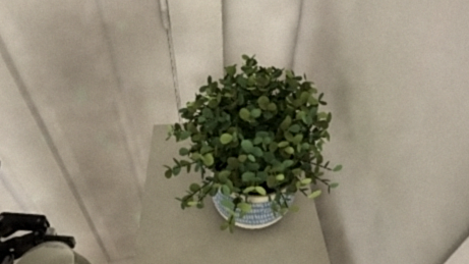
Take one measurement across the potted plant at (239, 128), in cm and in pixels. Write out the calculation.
Physical size ≈ 21.7 cm
Edge pixels: (208, 75), (286, 210)
Size in pixels = √((286 - 208)² + (210 - 75)²) = 156 px
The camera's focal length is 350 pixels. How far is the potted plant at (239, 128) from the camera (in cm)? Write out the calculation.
Depth = focal length × physical size / size in pixels = 350 × 21.7 / 156 = 48.7 cm
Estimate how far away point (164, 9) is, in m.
0.75
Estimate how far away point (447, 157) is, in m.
0.33
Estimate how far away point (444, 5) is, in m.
0.33
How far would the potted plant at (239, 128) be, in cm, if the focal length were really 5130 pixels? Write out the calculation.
Depth = focal length × physical size / size in pixels = 5130 × 21.7 / 156 = 713.6 cm
